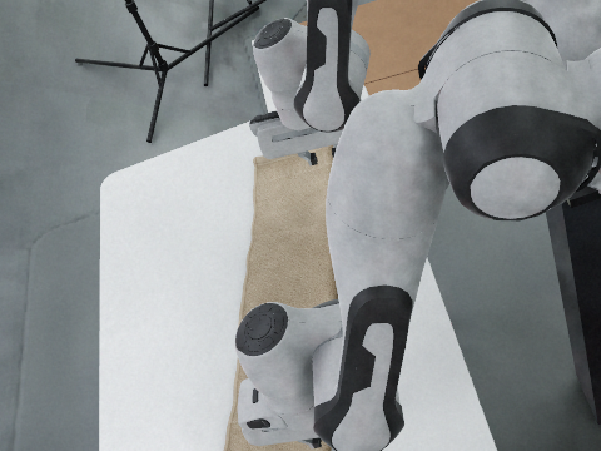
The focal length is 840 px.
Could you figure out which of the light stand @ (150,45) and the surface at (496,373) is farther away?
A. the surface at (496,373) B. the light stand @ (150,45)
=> B. the light stand @ (150,45)
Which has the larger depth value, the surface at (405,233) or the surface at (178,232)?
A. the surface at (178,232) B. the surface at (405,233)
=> A. the surface at (178,232)
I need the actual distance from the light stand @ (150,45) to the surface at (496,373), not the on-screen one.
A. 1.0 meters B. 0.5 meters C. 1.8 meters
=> C. 1.8 meters
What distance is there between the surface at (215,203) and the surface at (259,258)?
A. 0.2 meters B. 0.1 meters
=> A. 0.2 meters
